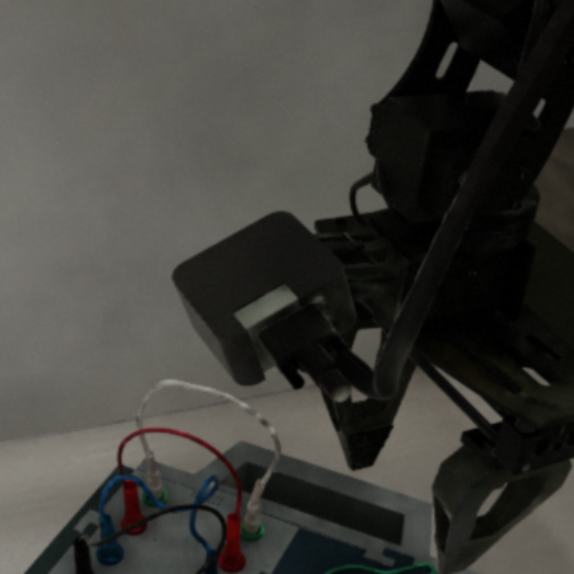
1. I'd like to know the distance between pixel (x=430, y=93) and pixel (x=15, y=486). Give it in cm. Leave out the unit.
43.5
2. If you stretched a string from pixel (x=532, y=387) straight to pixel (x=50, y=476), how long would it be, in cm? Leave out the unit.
42.9
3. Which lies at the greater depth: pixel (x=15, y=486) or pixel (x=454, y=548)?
pixel (x=15, y=486)
